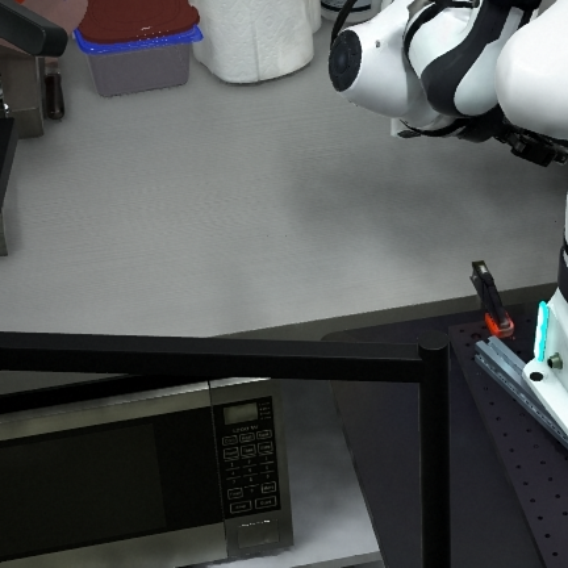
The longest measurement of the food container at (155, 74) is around 0.4 ft.
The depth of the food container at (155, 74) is 8.2 ft.
